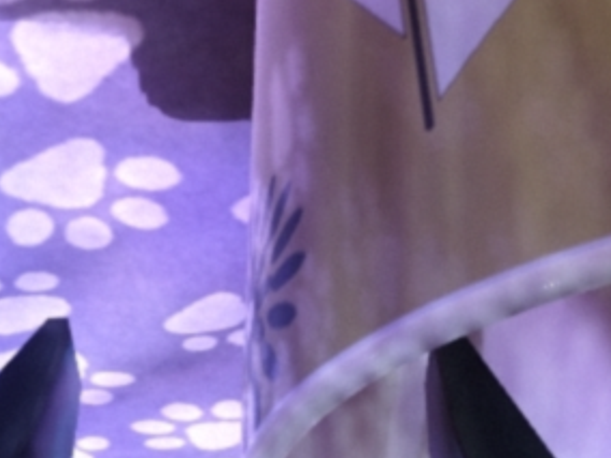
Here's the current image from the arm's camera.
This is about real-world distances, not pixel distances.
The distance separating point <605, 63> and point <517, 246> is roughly 16 millimeters.
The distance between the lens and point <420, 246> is 75 millimeters.
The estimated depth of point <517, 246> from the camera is 69 millimeters.
